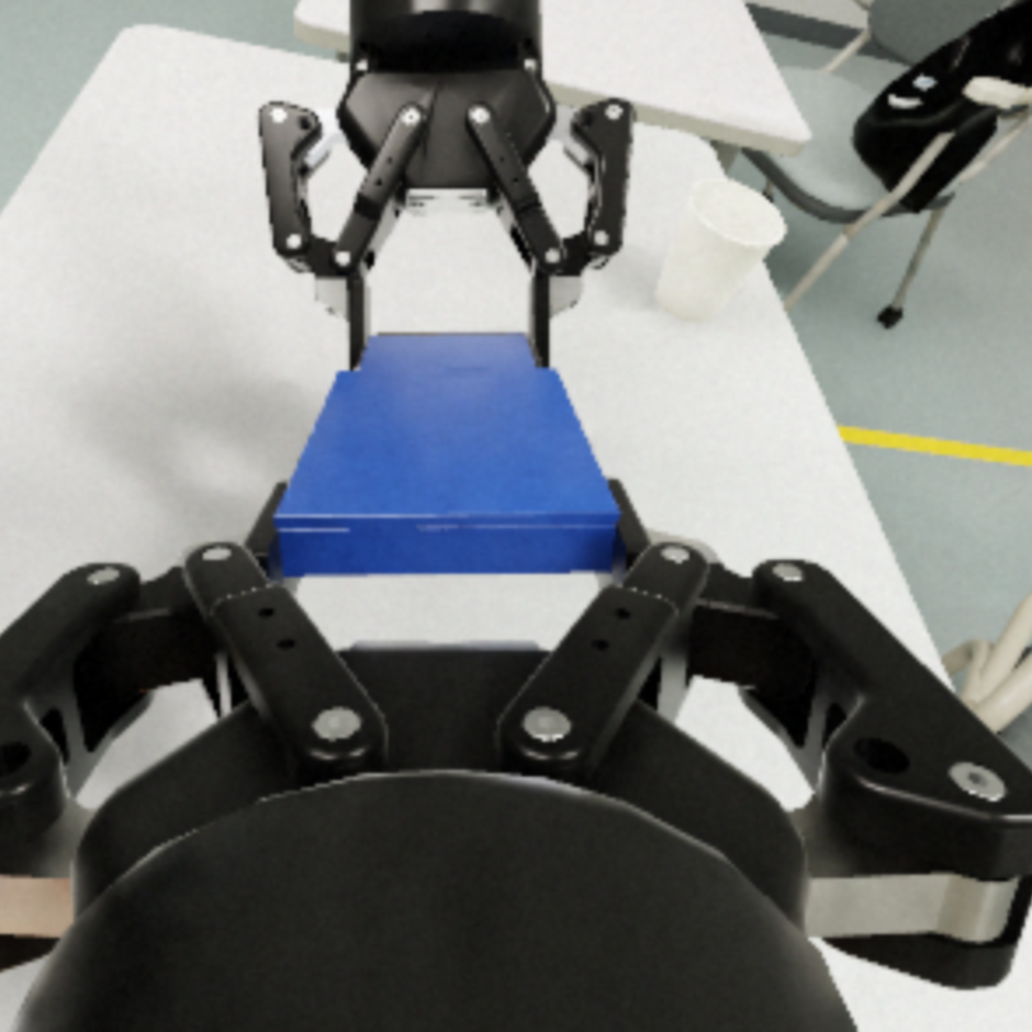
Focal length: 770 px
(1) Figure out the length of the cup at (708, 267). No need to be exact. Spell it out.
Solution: Four inches
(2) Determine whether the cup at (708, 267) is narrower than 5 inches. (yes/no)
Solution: Yes
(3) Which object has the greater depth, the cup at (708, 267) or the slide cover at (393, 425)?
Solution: The cup
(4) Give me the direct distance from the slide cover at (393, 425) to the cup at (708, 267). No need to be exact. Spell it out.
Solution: Seventeen inches
